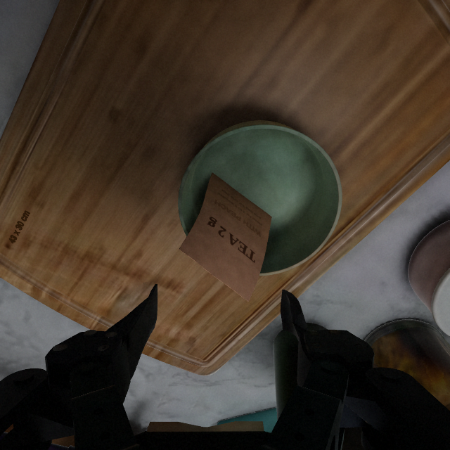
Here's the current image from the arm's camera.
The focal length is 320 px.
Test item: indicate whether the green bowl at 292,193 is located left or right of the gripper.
right

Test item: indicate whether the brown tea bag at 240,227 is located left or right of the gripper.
right

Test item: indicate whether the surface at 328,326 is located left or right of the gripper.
right

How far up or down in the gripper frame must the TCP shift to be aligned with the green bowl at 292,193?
6.3 centimeters up

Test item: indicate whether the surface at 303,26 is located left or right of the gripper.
right

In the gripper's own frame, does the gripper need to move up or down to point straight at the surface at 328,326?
Down

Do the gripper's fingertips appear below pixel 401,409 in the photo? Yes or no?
No

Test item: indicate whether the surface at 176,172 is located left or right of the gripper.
left

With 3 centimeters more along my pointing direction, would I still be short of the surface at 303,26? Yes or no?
Yes

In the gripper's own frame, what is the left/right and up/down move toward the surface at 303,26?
5.6 centimeters right, 17.8 centimeters up

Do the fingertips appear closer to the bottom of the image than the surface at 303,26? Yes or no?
Yes

